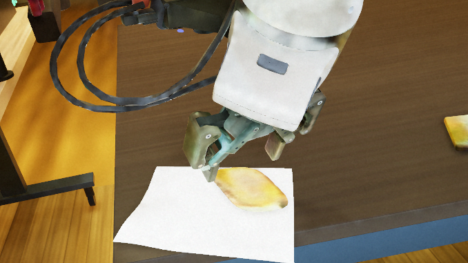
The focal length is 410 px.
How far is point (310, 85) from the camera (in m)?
0.27
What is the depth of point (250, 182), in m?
0.50
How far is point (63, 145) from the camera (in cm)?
217.3
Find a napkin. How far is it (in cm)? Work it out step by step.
Location: (204, 221)
Edges: (142, 200), (294, 216)
Size in pixels = sqrt((294 - 142)^2 + (216 - 200)^2) = 153 px
Physical size: about 18.3 cm
Depth = focal length * physical size / size in pixels = 410 * 18.3 / 153 = 49.0 cm
